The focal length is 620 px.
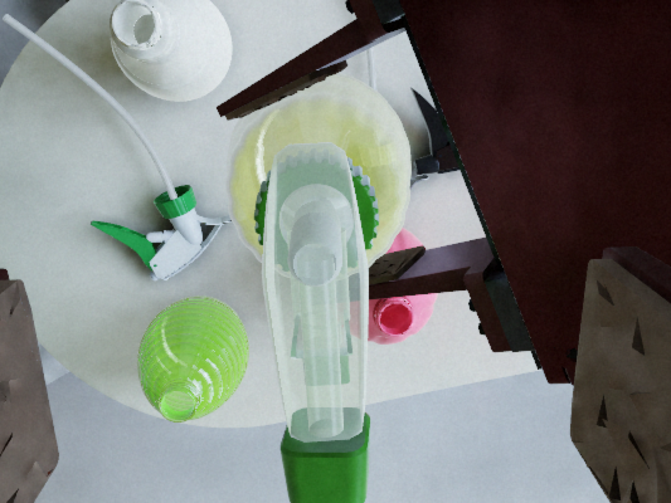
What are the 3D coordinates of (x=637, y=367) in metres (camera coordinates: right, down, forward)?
(0.027, 0.010, 0.055)

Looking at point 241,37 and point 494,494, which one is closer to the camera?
point 241,37

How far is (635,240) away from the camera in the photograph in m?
0.14

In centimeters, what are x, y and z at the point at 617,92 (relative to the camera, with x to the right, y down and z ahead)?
(6.0, -3.4, 13.1)

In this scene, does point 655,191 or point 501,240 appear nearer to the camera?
point 655,191

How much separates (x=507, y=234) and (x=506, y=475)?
1.01 metres

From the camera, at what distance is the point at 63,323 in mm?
535

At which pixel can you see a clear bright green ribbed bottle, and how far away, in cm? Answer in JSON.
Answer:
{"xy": [193, 372], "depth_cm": 43.0}

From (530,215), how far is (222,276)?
0.41m

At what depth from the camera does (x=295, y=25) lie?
0.49 m

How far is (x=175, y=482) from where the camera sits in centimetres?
102.2

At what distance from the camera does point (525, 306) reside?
0.542ft

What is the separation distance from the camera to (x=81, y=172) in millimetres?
508

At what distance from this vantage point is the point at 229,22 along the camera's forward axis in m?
0.49

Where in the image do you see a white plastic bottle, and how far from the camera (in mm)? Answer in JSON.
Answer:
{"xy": [188, 32], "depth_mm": 382}

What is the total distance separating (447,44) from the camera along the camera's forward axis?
5.75 inches

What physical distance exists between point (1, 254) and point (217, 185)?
0.612ft

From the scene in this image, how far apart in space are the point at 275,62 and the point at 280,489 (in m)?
0.77

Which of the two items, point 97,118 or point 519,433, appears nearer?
point 97,118
